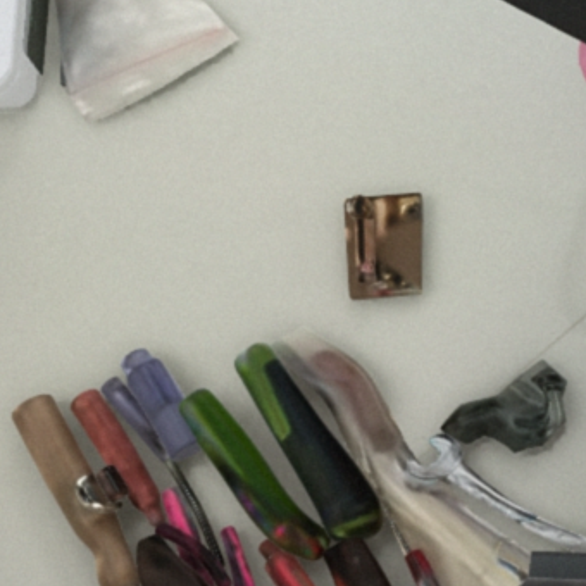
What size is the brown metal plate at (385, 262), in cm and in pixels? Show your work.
Actual span: about 5.4 cm
Edge pixels: (383, 194), (387, 297)
Span in the image = sqrt((387 - 383)^2 + (297 - 194)^2) = 103 px
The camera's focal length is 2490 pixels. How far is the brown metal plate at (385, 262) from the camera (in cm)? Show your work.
Depth = focal length * actual span / span in the image = 2490 * 5.4 / 103 = 130.5 cm
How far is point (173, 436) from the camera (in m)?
1.263
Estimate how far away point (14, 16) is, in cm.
132.6
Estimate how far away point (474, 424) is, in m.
1.227
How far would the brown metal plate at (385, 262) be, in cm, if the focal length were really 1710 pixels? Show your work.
Depth = focal length * actual span / span in the image = 1710 * 5.4 / 103 = 89.7 cm
